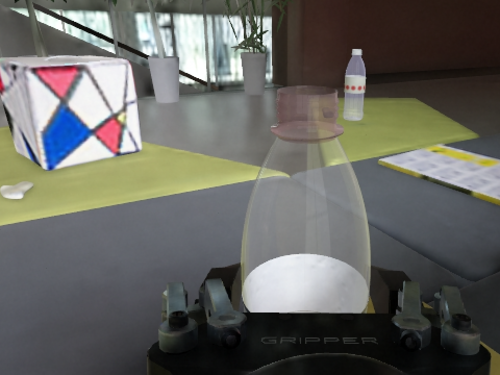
Prompt: Find the true width of the white patterned bag. I need it in m. Roughly is fine. Use a full sentence.
Response: The physical width of the white patterned bag comes out to 0.28 meters.

Prompt: how far is the clear water bottle at x=284, y=273 from the white patterned bag at x=99, y=96 in real life
I need it in m. Roughly is fine. Reply in plain English.
Response: Straight-line distance, the white patterned bag at x=99, y=96 to the clear water bottle at x=284, y=273: 0.86 meters.

Prompt: Depth estimate for the white patterned bag, please. I need it in m. Roughly is fine. Use a full sentence.
Response: Measured from the camera, the white patterned bag is 0.89 meters away.

